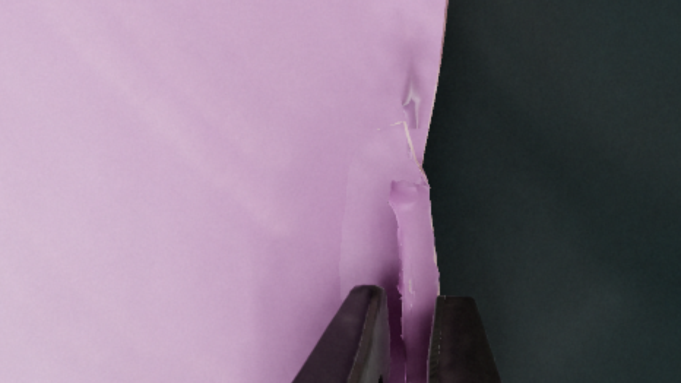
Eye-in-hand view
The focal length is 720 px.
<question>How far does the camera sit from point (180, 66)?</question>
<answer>The photo places point (180, 66) at a depth of 0.100 metres.</answer>
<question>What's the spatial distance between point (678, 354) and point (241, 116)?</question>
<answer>Measured point to point, point (678, 354) and point (241, 116) are 0.124 metres apart.</answer>
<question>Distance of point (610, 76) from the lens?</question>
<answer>The distance between the lens and point (610, 76) is 0.143 metres.</answer>
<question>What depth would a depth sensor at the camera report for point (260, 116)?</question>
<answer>From the look of it, point (260, 116) is 0.101 metres from the camera.</answer>
